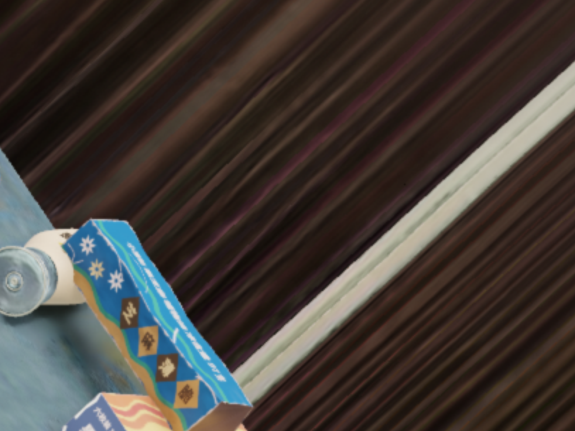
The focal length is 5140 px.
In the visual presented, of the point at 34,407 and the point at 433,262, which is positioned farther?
the point at 433,262

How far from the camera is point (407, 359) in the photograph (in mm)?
4764

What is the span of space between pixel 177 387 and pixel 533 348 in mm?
528

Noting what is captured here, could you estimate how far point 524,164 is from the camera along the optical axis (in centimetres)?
477.8

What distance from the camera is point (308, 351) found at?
4893 mm

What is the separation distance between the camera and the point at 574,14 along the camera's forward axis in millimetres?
4747

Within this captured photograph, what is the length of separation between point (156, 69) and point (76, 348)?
0.55 meters

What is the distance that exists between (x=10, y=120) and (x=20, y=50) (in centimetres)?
7.7

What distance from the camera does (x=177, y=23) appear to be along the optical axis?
4.75m

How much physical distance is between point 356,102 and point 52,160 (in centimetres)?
29.2

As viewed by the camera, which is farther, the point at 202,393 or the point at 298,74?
the point at 298,74

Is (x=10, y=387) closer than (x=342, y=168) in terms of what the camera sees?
Yes

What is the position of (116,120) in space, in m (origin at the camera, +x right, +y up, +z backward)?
(-0.160, 0.089, -4.803)

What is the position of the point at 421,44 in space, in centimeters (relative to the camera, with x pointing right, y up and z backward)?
(12.4, 15.8, -475.9)

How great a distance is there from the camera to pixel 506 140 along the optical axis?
479.5 cm

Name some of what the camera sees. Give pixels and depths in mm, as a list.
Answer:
- blue cookie box (147, 325): 4208 mm

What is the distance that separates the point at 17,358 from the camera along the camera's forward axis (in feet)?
13.74

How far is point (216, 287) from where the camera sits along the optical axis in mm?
4899
